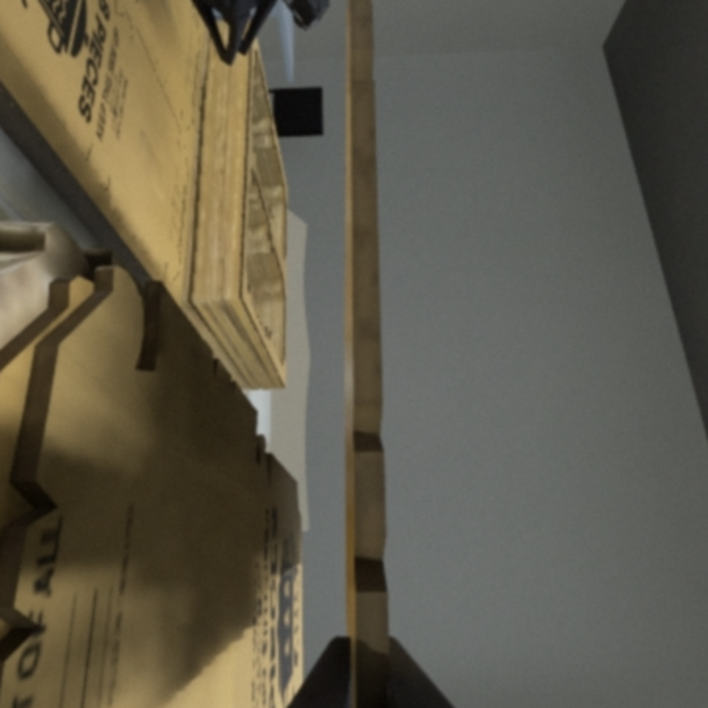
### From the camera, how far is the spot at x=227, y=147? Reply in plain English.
The estimated depth of the spot at x=227, y=147 from the camera is 28.6 inches.

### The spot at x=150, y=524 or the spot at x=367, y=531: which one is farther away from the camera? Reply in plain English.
For the spot at x=150, y=524 versus the spot at x=367, y=531, the deeper object is the spot at x=150, y=524.

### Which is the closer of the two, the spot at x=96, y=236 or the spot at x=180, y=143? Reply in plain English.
Depth-wise, of the spot at x=96, y=236 and the spot at x=180, y=143, the nearer is the spot at x=96, y=236.

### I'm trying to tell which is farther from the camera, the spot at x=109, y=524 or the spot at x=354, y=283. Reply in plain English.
Depth comparison of the spot at x=109, y=524 and the spot at x=354, y=283: the farther is the spot at x=109, y=524.

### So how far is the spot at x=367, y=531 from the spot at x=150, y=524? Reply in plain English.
The spot at x=150, y=524 lies at a distance from the spot at x=367, y=531 of about 3.0 inches.

